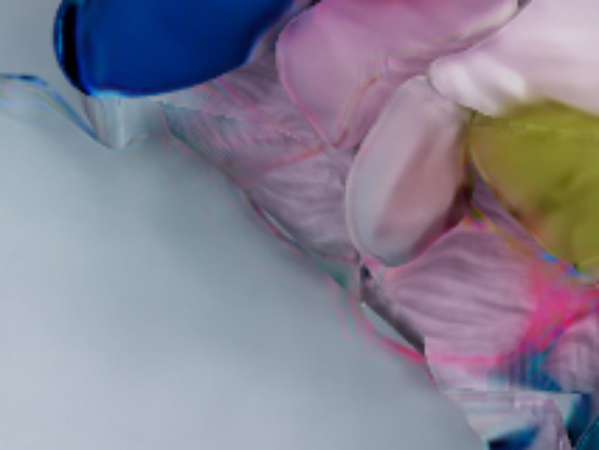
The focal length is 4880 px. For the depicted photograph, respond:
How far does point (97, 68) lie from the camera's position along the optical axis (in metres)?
1.894

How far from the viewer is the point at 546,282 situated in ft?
6.038

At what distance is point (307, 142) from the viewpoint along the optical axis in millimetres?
1867

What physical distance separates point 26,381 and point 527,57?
237 millimetres

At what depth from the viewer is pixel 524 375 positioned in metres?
1.839

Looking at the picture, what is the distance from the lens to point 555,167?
71.11 inches

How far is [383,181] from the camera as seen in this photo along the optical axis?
1826 millimetres

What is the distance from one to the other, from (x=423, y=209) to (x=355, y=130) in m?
0.040

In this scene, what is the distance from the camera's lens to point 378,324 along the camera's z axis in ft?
6.223

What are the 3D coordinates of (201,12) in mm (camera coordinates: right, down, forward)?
(-38, -82, 1883)

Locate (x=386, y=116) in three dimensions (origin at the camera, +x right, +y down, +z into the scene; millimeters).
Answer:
(32, -40, 1819)

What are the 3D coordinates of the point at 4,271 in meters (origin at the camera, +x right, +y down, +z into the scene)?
(-0.115, 0.018, 1.908)

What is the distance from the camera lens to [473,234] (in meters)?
1.867

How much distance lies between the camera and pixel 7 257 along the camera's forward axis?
191.3 centimetres
